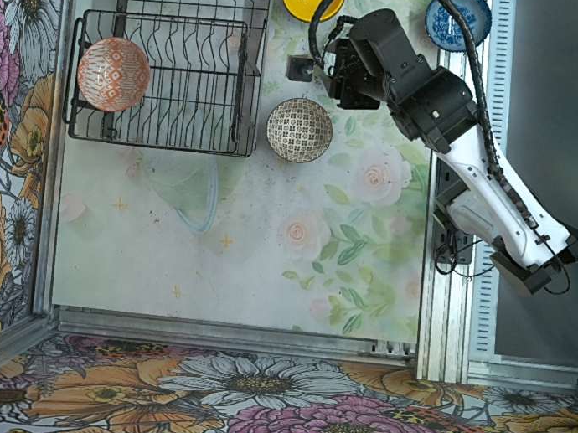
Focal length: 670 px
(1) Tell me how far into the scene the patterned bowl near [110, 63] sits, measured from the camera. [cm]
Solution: Around 108.6 cm
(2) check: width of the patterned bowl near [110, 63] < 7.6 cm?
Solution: No
